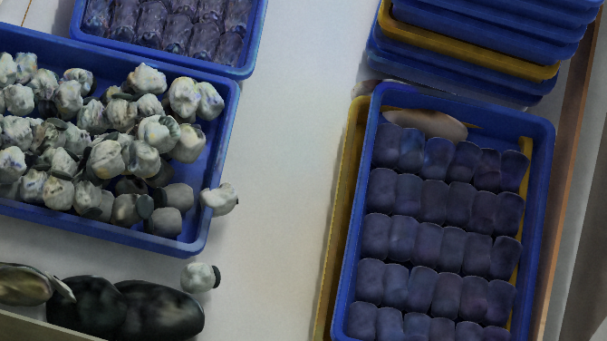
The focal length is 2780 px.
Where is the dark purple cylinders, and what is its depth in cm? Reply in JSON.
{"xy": [424, 285], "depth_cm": 355.3}
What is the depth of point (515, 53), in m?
3.63
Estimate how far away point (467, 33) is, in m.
3.61
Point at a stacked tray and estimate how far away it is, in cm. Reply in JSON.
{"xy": [539, 88], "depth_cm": 366.9}
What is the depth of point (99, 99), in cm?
365.9
